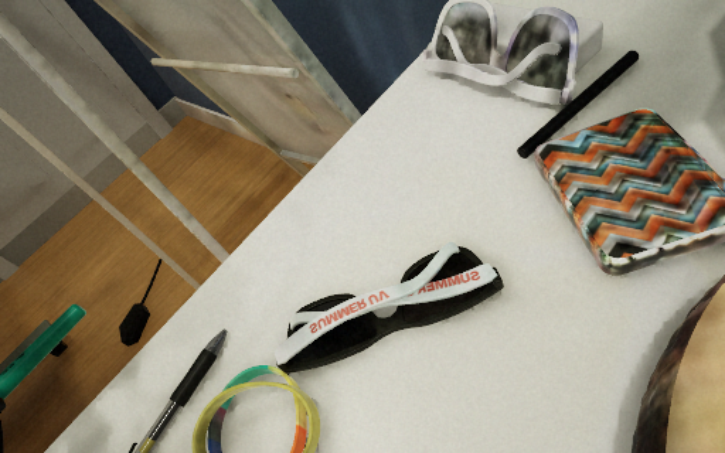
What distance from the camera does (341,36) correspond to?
3.215 feet

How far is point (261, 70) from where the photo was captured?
814 millimetres

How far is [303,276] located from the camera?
339 mm

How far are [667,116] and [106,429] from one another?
1.443 feet

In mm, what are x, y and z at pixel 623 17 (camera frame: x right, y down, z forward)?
(223, -179, 393)

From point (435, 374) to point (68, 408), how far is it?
4.759 feet

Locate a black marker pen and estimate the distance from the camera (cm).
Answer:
(541,139), 33.0 cm

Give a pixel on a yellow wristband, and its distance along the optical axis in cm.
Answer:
(313, 416), 25.2 cm

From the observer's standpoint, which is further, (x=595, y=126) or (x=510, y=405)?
(x=595, y=126)

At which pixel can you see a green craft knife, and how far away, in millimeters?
(51, 339), 270 millimeters

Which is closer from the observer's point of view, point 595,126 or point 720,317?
point 720,317

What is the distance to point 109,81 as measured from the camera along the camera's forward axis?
189.1 centimetres

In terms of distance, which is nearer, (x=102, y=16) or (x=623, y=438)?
(x=623, y=438)

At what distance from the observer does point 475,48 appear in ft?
1.329

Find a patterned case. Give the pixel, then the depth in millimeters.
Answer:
(680,208), 254 millimeters

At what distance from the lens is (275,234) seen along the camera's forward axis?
377mm

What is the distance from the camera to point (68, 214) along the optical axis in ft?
6.379

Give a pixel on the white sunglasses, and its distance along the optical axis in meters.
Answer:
(555, 31), 0.342 meters

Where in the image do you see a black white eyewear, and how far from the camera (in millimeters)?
(336, 333), 294 millimeters

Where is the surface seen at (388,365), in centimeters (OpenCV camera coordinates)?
(1.6, 8.3, 27.4)

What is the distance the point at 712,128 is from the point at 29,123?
2.090 metres

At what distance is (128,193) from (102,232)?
20.6 centimetres

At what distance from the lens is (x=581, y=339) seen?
0.246m
